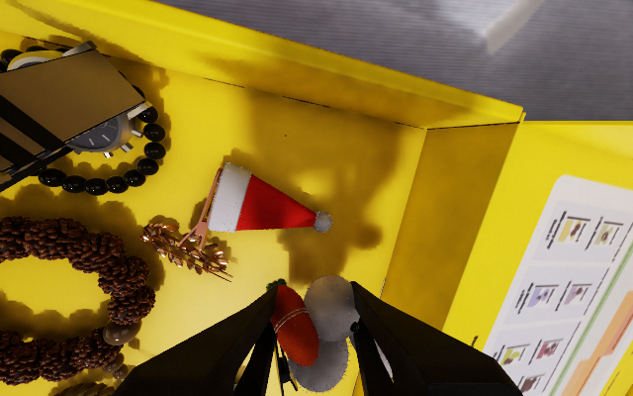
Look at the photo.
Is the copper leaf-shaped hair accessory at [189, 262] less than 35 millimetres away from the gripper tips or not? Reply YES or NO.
NO
